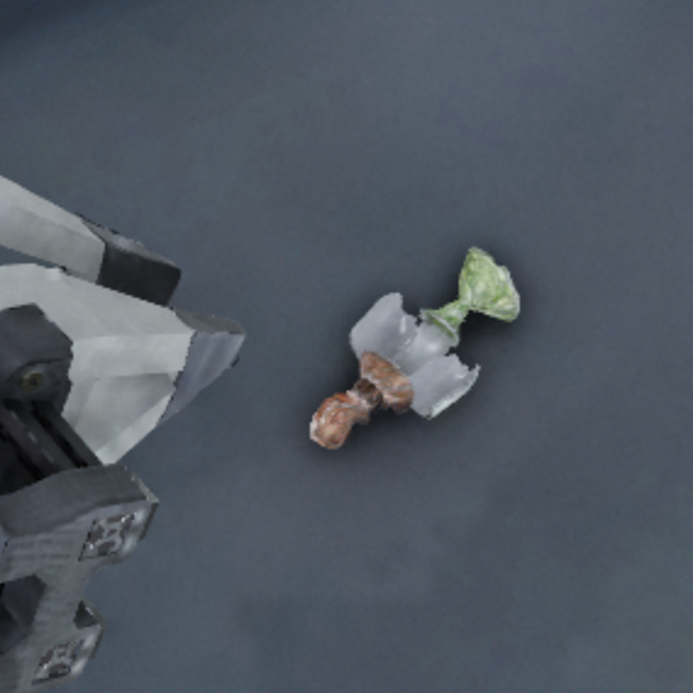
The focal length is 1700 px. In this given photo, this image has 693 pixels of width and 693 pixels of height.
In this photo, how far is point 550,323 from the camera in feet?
1.630

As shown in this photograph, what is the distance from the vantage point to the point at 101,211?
0.501 metres

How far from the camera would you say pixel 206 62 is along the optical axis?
1.734 feet

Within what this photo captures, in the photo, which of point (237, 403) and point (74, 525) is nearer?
point (74, 525)

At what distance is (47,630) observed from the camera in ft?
0.985

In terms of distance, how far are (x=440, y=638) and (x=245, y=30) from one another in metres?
0.203

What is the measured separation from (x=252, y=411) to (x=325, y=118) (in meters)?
0.102

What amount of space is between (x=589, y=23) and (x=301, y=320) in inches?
5.66

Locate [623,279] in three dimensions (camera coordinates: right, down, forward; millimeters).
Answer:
(81, -20, 505)

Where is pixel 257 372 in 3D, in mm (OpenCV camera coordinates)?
(-25, 7, 482)

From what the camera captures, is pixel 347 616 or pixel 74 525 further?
pixel 347 616

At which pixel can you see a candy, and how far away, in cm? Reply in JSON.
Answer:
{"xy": [396, 359], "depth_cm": 48.4}

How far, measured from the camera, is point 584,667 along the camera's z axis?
45.2 centimetres

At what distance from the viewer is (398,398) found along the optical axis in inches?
18.58

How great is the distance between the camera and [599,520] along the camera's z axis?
1.544 ft

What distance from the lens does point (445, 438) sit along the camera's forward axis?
0.478 metres

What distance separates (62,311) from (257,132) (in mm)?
209

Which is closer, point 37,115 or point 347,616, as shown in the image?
point 347,616
